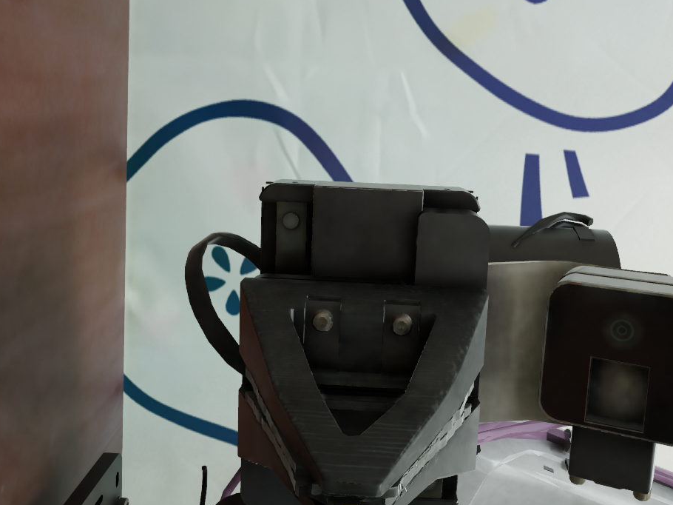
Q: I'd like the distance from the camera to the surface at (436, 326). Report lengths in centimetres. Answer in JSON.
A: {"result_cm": 19.0}
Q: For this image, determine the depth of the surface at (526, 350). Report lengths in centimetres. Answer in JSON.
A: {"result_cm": 23.7}
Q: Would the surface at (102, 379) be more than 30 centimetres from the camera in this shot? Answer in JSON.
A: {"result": true}
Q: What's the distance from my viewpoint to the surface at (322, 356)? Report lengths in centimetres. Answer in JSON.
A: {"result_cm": 19.8}
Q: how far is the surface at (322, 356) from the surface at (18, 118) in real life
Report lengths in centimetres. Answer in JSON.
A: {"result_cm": 26.6}
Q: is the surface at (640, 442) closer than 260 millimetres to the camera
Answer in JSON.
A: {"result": true}
